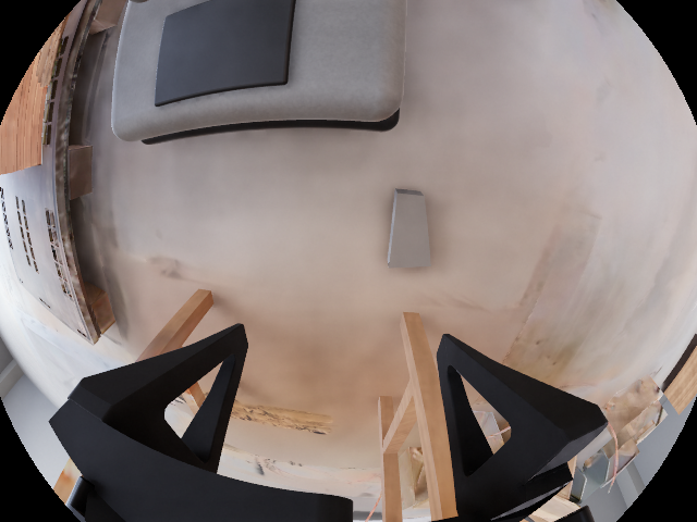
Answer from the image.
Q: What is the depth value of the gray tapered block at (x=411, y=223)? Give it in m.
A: About 0.465 m.
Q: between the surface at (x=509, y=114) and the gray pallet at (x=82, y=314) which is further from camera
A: The gray pallet at (x=82, y=314).
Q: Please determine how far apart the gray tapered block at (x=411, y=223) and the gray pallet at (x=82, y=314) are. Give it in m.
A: About 1.018 m.
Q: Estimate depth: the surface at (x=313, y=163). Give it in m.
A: About 0.459 m.
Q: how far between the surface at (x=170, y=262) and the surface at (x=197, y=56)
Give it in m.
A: About 0.516 m.
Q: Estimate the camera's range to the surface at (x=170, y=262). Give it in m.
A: About 0.561 m.
